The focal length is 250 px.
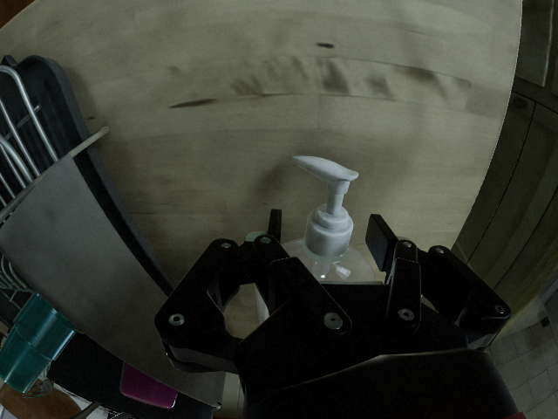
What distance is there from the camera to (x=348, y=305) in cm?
8.5

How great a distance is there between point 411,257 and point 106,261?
0.167m

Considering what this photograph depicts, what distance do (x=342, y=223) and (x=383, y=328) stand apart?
0.084m

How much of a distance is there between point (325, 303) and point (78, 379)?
0.389 metres

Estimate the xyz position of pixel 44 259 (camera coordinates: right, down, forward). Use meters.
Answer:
(-0.111, 0.024, 0.082)

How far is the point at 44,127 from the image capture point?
126 millimetres

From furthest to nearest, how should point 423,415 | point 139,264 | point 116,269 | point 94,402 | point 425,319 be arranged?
1. point 94,402
2. point 139,264
3. point 116,269
4. point 425,319
5. point 423,415

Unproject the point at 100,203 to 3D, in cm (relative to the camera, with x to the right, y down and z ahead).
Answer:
(-13.7, -0.4, 16.3)

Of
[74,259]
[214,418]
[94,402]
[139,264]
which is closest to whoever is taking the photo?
[74,259]

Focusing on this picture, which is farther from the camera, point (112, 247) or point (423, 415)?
point (112, 247)

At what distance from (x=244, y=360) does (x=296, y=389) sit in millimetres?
28

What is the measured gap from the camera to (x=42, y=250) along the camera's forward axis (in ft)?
0.269

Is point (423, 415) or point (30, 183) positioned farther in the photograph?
point (30, 183)

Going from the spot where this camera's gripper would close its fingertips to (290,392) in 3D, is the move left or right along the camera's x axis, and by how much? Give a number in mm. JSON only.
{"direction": "left", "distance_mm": 29}

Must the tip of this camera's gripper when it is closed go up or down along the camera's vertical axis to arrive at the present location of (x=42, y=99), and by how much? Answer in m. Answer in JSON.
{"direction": "up", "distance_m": 0.086}

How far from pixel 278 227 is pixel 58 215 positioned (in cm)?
12.0

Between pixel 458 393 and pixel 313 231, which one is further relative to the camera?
pixel 313 231

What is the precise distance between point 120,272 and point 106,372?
0.240 metres

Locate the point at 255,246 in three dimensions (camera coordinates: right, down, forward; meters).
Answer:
(-0.011, 0.017, 0.117)

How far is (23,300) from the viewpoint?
9.25 inches

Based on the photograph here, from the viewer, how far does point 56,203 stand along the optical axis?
9.5cm

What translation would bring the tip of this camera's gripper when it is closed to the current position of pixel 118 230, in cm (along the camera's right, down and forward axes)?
(-16.2, 0.9, 0.9)

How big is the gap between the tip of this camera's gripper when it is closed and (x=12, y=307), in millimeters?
454

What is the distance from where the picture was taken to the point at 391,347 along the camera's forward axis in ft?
0.217

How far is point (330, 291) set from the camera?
3.64 inches

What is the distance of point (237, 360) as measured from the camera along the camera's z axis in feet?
0.219

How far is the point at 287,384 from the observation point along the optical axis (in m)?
0.056
